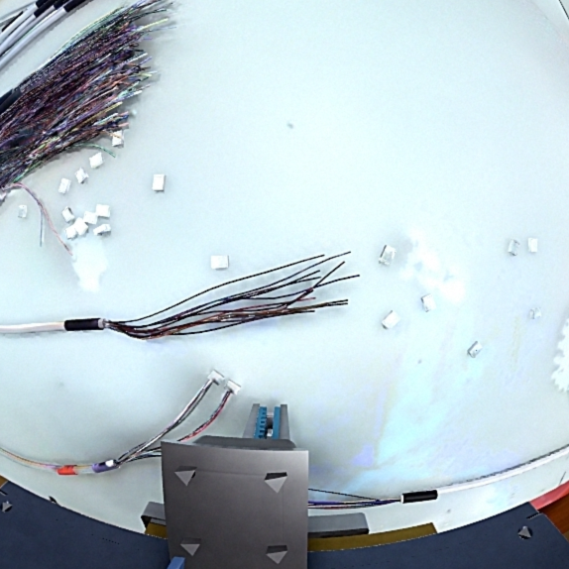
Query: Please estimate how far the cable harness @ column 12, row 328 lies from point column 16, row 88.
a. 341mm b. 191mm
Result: b.
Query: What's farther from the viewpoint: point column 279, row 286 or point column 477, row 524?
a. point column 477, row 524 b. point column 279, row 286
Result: b.
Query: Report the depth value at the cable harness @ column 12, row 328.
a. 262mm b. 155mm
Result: b.
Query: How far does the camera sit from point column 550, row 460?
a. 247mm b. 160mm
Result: b.
